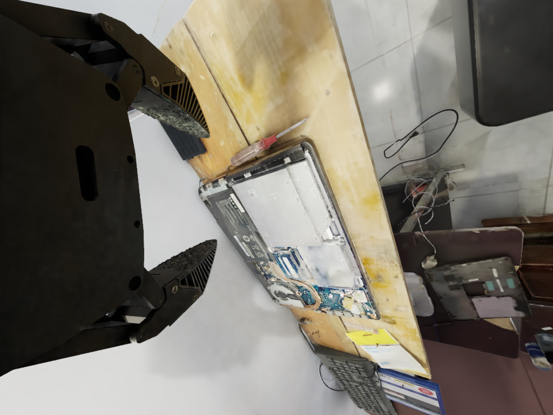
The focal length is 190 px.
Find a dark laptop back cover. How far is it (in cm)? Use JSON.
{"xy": [499, 275], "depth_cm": 61.6}
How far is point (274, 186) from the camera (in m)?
0.251
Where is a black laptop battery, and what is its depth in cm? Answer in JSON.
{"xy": [242, 227], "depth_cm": 33.4}
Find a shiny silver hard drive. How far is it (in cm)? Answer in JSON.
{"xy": [319, 258], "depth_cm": 29.9}
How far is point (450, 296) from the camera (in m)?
0.721
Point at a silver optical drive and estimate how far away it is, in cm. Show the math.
Pixel: (285, 221)
Edge pixels: (263, 158), (302, 246)
Size in the image = √((302 − 263)² + (246 − 158)²) = 96 px
Actual size ≈ 14.4 cm
Distance = focal length × actual size / size in the image = 190 × 14.4 / 96 = 28.5 cm
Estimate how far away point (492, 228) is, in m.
0.568
